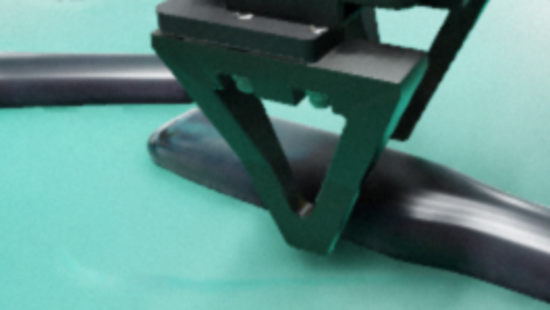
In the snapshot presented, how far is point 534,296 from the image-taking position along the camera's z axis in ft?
0.65

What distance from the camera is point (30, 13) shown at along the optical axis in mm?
434

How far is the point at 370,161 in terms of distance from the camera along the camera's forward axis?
17.4 cm

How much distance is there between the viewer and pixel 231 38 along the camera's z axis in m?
0.17

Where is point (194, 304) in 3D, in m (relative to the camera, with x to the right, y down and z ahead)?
(-0.023, 0.044, 0.209)

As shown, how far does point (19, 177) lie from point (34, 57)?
0.250 feet

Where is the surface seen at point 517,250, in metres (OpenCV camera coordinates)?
(0.073, 0.029, 0.200)

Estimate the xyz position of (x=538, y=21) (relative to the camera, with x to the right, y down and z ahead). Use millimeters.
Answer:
(159, -80, 393)

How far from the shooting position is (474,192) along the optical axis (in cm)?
21.6

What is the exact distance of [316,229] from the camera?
20.6cm

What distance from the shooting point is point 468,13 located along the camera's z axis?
0.23m

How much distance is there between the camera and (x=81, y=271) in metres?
0.23

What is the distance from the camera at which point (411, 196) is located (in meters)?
0.22
